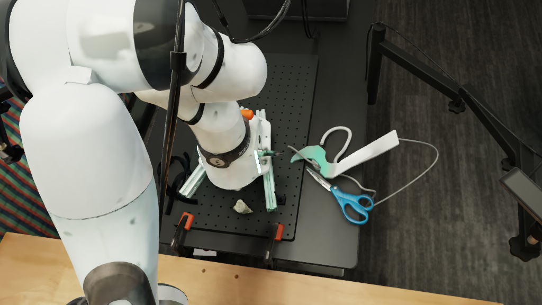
sensor-to-spot at pixel (183, 168) distance (mm): 1091
more remote of the spot at pixel (61, 144) and the blue handled scissors at (343, 200): blue handled scissors at (343, 200)
camera depth of the spot at pixel (310, 131) (mm): 1121
Euclidean the spot at pixel (310, 131)–the blue handled scissors at (343, 200) (mm): 232
the spot at pixel (93, 273) range from camera (mm): 395
which farther the spot at pixel (223, 243) or the spot at pixel (241, 82): spot at pixel (223, 243)
true distance the spot at pixel (93, 273) to the spot at pixel (241, 82) (mm): 399
